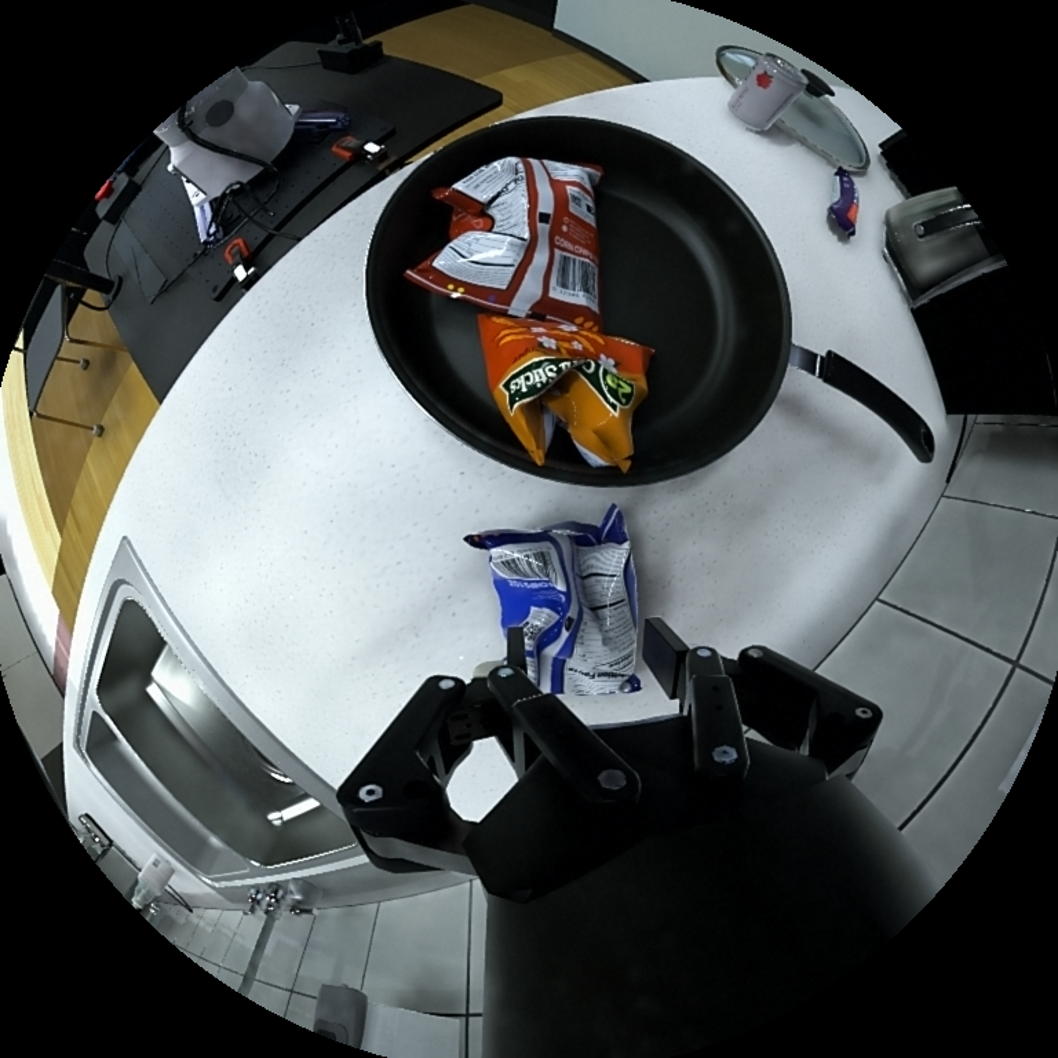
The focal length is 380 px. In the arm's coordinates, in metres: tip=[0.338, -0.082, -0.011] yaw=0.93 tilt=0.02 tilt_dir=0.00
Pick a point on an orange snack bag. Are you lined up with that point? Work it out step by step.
Orange snack bag: pixel (602, 374)
Going straight down, the gripper lands at: (567, 603)
Gap right in the picture: about 0.016 m
Gap up in the picture: about 0.122 m
Picture right, in the arm's axes = (cos(yaw), sin(yaw)) = (cos(0.93), sin(0.93)) = (0.598, 0.802)
Picture up, in the arm's axes = (-sin(yaw), cos(yaw)) = (-0.802, 0.598)
Move = gap right * picture right + gap up * picture up = 0.016 * (0.598, 0.802) + 0.122 * (-0.802, 0.598) = (-0.088, 0.086) m
Target = tip + move = (0.338, -0.082) + (-0.088, 0.086) = (0.250, 0.004) m
Length of the move = sqrt((-0.088)^2 + 0.086^2) = 0.123 m
Lined up (within 0.02 m)? 0.123 >= 0.02, so no
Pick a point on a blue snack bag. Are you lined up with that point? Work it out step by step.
Blue snack bag: pixel (577, 598)
Going straight down, the gripper lands at: (567, 603)
Gap right in the picture: about 0.008 m
Gap up in the picture: about 0.000 m
Picture right, in the arm's axes = (cos(yaw), sin(yaw)) = (cos(0.93), sin(0.93)) = (0.598, 0.802)
Picture up, in the arm's axes = (-sin(yaw), cos(yaw)) = (-0.802, 0.598)
Move = gap right * picture right + gap up * picture up = 0.008 * (0.598, 0.802) + 0.000 * (-0.802, 0.598) = (0.005, 0.006) m
Target = tip + move = (0.338, -0.082) + (0.005, 0.006) = (0.343, -0.076) m
Length of the move = sqrt(0.005^2 + 0.006^2) = 0.008 m
Lined up (within 0.02 m)? 0.008 < 0.02, so yes
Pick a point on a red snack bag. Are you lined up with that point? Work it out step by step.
Red snack bag: pixel (511, 248)
Going straight down, the gripper lands at: (567, 603)
Gap right in the picture: about -0.026 m
Gap up in the picture: about 0.209 m
Picture right, in the arm's axes = (cos(yaw), sin(yaw)) = (cos(0.93), sin(0.93)) = (0.598, 0.802)
Picture up, in the arm's axes = (-sin(yaw), cos(yaw)) = (-0.802, 0.598)
Move = gap right * picture right + gap up * picture up = -0.026 * (0.598, 0.802) + 0.209 * (-0.802, 0.598) = (-0.183, 0.104) m
Target = tip + move = (0.338, -0.082) + (-0.183, 0.104) = (0.155, 0.022) m
Length of the move = sqrt((-0.183)^2 + 0.104^2) = 0.210 m
Lined up (within 0.02 m)? 0.210 >= 0.02, so no
